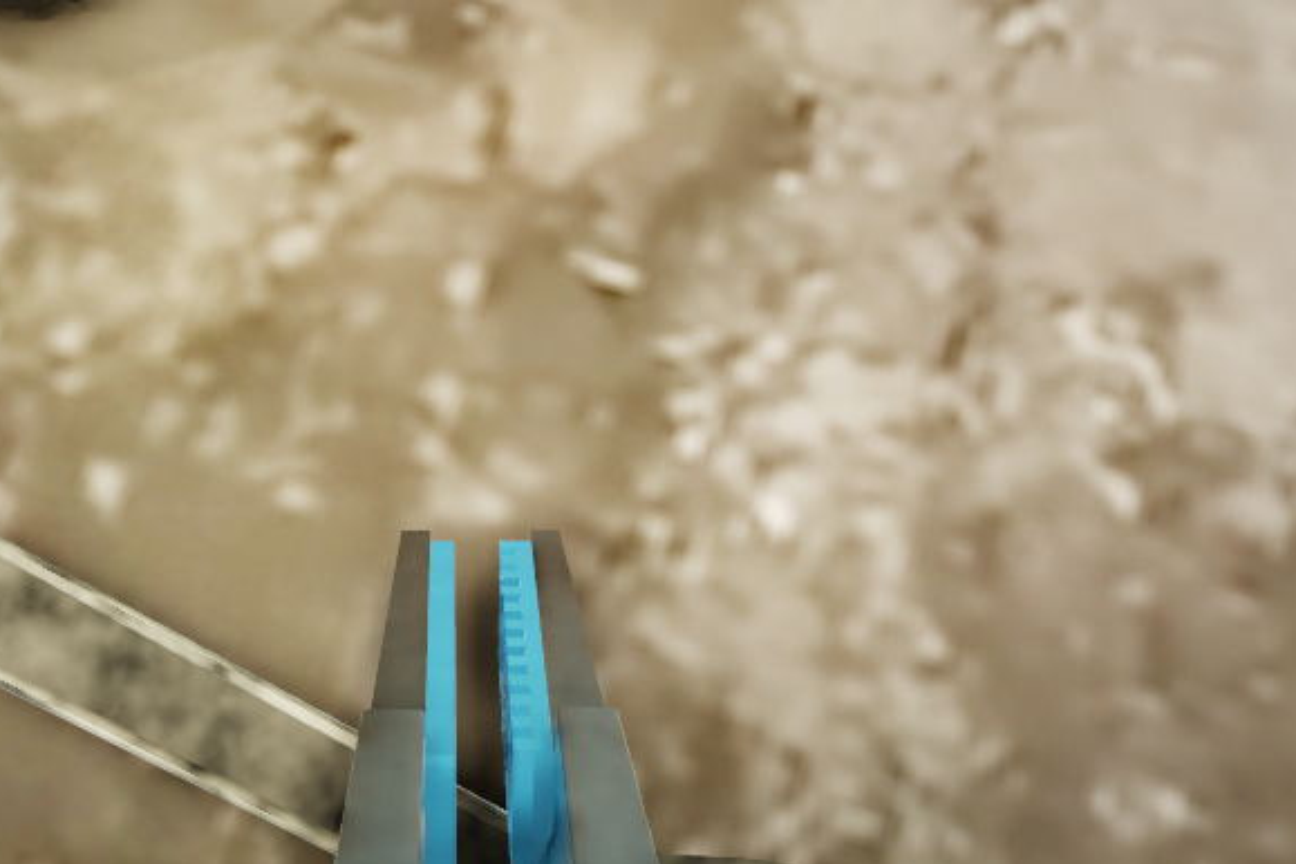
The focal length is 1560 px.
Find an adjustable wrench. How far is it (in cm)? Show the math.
Pixel: (256, 766)
Endpoints: (72, 722), (129, 608)
Size in pixels = √((129 − 72)² + (722 − 608)²) = 127 px
True size ≈ 1.6 cm
Depth = focal length × true size / size in pixels = 1560 × 1.6 / 127 = 19.7 cm
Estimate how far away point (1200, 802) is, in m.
0.201
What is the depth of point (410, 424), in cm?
21.6
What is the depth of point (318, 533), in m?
0.212
